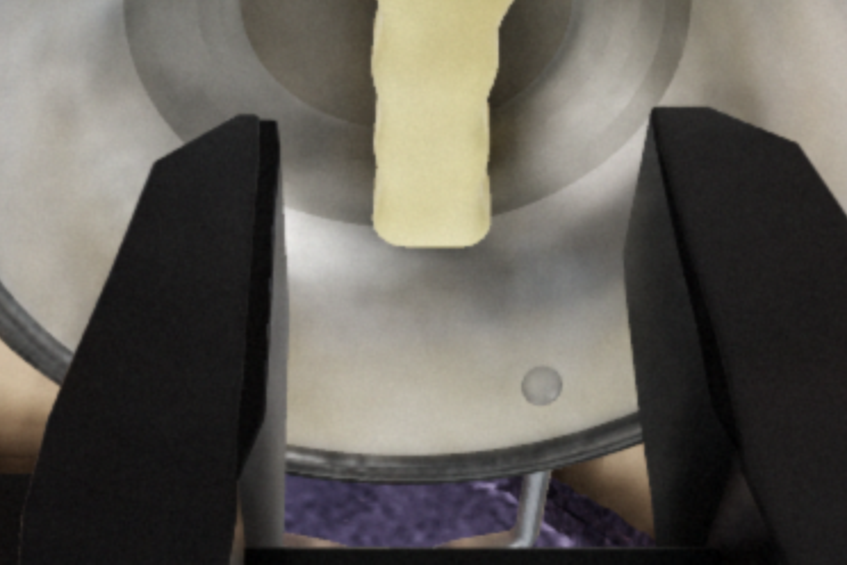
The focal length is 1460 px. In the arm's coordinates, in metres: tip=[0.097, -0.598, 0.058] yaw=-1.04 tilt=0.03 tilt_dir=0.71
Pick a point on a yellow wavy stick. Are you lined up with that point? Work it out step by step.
Yellow wavy stick: at (438, 53)
Going straight down, the gripper lands at: (448, 45)
Error right in the image ≈ -0.001 m
Error up in the image ≈ -0.001 m
Image right, in the arm's axes = (cos(yaw), sin(yaw)) = (cos(-1.04), sin(-1.04)) = (0.506, -0.862)
Image up, in the arm's axes = (-sin(yaw), cos(yaw)) = (0.862, 0.506)
Move = error right × image right + error up × image up = -0.001 × (0.506, -0.862) + (-0.001) × (0.862, 0.506) = (-0.001, 0.000) m
New position = tip + move = (0.097, -0.598) + (-0.001, 0.000) = (0.096, -0.598) m
Distance to move = √((-0.001)² + 0.000²) = 0.001 m
Lined up (within 0.02 m)? 0.001 < 0.02, so yes
